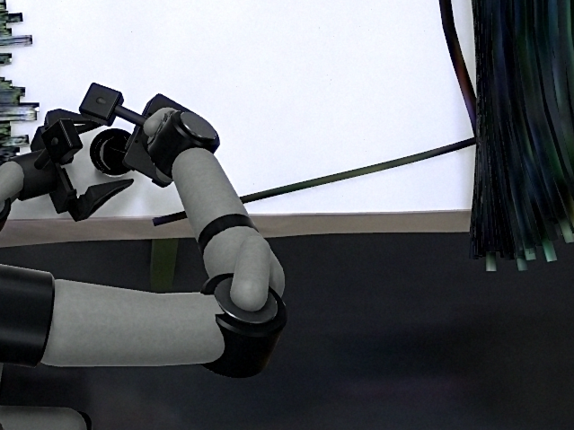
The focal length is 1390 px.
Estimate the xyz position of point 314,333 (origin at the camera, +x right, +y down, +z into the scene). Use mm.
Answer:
(52, 224, 2627)

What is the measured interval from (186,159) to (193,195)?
0.054 m

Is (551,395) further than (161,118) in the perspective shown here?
Yes

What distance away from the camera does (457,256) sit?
2706 mm

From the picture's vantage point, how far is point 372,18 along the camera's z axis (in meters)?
1.975

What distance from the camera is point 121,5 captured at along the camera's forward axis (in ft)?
6.356

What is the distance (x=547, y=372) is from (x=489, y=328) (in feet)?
0.450

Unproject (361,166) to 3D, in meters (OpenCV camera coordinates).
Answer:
(0.102, -0.066, 1.904)

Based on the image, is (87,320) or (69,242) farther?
(69,242)

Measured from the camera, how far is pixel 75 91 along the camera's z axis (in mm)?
1891

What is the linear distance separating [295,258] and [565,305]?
52.9 cm

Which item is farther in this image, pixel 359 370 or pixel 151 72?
pixel 359 370

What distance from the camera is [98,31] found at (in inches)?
75.65

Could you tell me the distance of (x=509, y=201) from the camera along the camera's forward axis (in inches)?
72.56

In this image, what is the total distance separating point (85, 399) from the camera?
2.540 metres

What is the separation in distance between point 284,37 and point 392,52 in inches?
6.08

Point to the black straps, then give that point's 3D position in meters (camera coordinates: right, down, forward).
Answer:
(566,76), at (0.382, -0.189, 1.912)

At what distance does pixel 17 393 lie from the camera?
2530 mm
